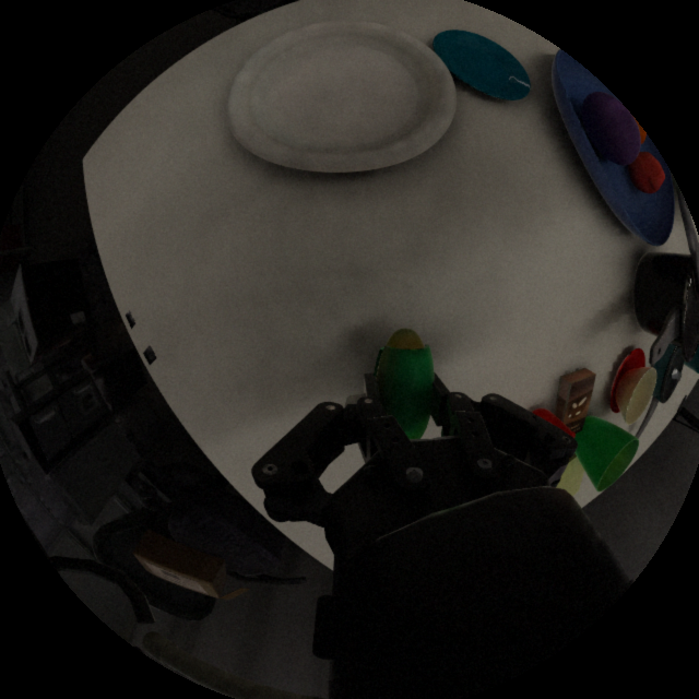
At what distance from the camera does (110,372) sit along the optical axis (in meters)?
0.82

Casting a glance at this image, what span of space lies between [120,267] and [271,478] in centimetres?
25.6

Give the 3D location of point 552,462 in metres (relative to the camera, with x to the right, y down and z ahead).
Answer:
(0.087, 0.049, 0.077)

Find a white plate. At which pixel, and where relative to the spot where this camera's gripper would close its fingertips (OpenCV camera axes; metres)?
(304, 108), offset (-0.070, -0.207, -0.043)

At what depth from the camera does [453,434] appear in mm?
102

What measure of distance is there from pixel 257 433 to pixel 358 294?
158 mm

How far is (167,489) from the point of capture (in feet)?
1.62

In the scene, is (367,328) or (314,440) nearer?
(314,440)

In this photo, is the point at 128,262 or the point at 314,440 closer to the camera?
the point at 314,440

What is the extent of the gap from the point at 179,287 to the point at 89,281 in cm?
163.3

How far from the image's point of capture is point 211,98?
120mm

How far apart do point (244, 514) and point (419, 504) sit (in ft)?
2.02

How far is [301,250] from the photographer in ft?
0.56

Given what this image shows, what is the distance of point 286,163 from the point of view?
0.435 ft

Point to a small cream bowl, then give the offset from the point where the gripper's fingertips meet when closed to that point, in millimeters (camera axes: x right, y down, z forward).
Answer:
(634, 380), offset (307, 15, -9)

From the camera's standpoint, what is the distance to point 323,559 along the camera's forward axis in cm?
30.8

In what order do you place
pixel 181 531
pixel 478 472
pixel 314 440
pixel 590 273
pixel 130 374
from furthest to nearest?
pixel 130 374
pixel 181 531
pixel 590 273
pixel 314 440
pixel 478 472

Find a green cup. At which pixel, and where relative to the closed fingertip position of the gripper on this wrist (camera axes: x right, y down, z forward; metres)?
[611, 445], offset (0.245, 0.079, -0.020)

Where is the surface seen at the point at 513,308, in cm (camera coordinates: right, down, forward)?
(13.7, -3.4, 17.8)

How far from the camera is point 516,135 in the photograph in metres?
0.13

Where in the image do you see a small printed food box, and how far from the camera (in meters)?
(579, 399), 0.184 meters
